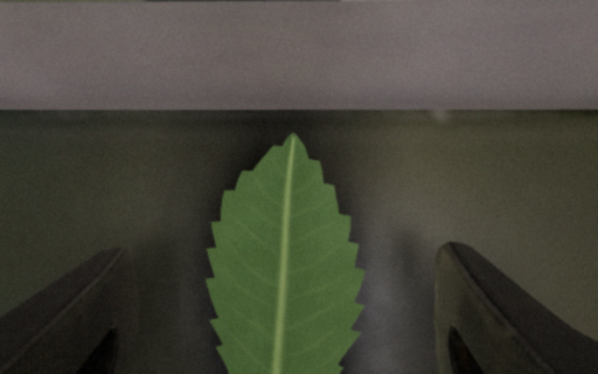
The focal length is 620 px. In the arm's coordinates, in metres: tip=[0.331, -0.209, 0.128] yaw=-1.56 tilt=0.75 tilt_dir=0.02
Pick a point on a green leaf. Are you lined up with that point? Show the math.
Green leaf: pixel (310, 276)
Going straight down, the gripper lands at: (290, 273)
Gap right in the image: about 0.005 m
Gap up in the image: about -0.001 m
Image right, in the arm's axes = (cos(yaw), sin(yaw)) = (cos(-1.56), sin(-1.56)) = (0.011, -1.000)
Image up, in the arm's axes = (-sin(yaw), cos(yaw)) = (1.000, 0.011)
Move = gap right * image right + gap up * image up = 0.005 * (0.011, -1.000) + (-0.001) * (1.000, 0.011) = (-0.001, -0.005) m
Target = tip + move = (0.331, -0.209) + (-0.001, -0.005) = (0.330, -0.214) m
Distance to move = sqrt((-0.001)^2 + (-0.005)^2) = 0.005 m
Lined up (within 0.02 m)? 0.005 < 0.02, so yes
